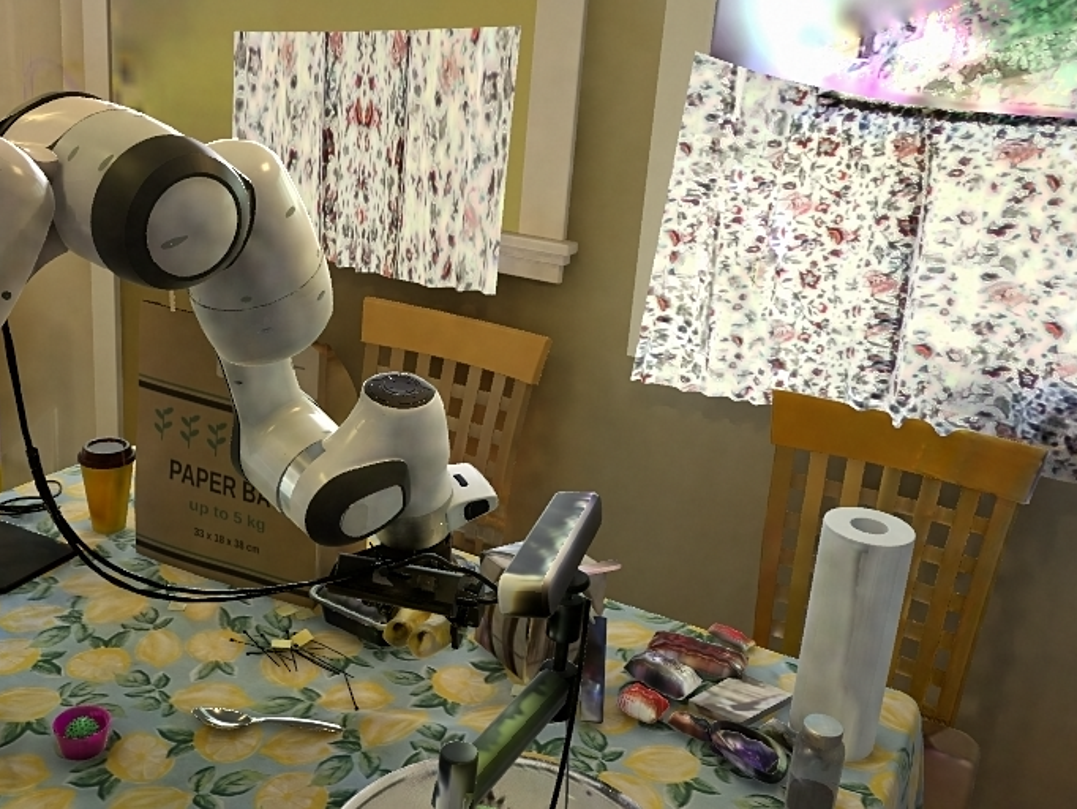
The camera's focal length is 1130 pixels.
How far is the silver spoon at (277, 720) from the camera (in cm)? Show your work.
Actual size ≈ 15.9 cm
Edge pixels: (194, 716), (336, 724)
Apparent size = √((336 − 194)² + (724 − 716)²) = 142 px
Distance from the camera = focal length × actual size / apparent size = 1130 × 15.9 / 142 = 126.5 cm
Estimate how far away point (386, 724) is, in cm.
129.5
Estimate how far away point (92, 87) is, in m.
2.68
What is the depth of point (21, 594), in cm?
152.1
